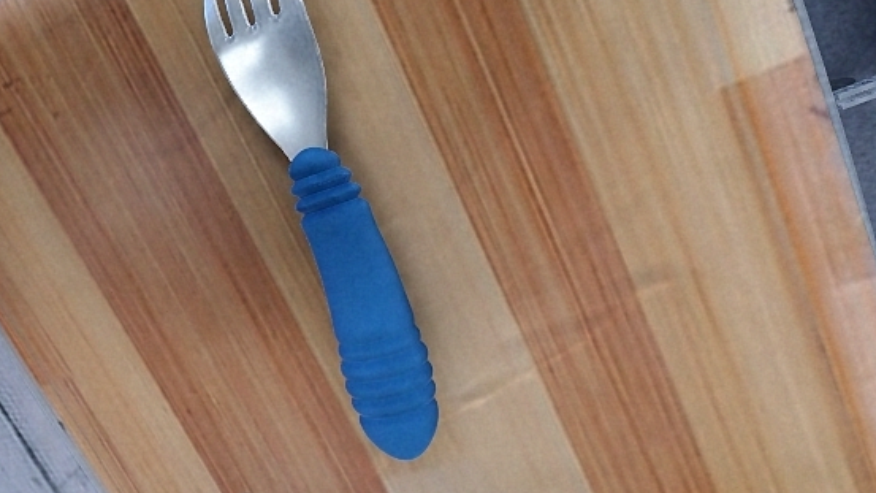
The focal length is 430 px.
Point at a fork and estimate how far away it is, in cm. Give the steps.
Pixel: (327, 195)
Endpoints: (250, 2), (412, 459)
Size in the image = √((412 − 250)² + (459 − 2)²) = 485 px
Physical size ≈ 11.8 cm
Distance = focal length × physical size / size in the image = 430 × 11.8 / 485 = 10.5 cm
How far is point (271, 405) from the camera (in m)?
0.14
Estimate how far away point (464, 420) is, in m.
0.13
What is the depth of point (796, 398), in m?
0.11
